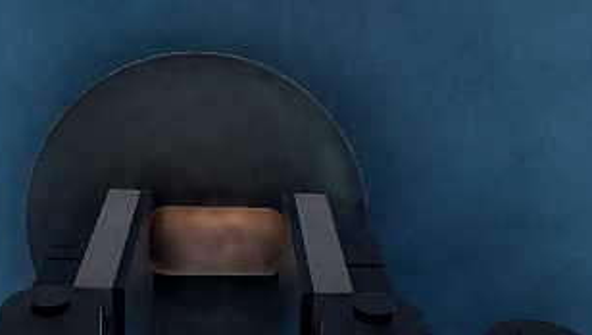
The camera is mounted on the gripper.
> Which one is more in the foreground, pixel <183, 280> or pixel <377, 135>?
pixel <183, 280>
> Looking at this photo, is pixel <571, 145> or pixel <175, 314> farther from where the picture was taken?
pixel <571, 145>
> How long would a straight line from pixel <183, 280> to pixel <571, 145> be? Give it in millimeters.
~84 millimetres
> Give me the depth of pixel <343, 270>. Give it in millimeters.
~128 millimetres
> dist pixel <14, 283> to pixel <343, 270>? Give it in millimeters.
~92 millimetres
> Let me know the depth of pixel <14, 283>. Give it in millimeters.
~193 millimetres
